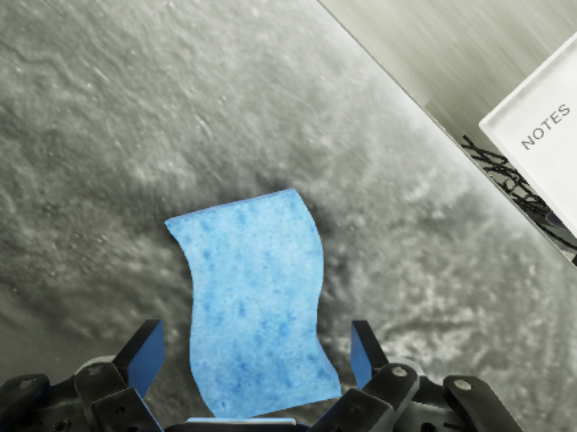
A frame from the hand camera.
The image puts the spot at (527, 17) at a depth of 39.5 in.
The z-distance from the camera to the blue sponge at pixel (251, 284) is 7.0 in.
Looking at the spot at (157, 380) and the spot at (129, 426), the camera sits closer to the spot at (129, 426).
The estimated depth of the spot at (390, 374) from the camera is 4.5 in.
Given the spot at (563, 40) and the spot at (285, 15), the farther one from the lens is the spot at (563, 40).
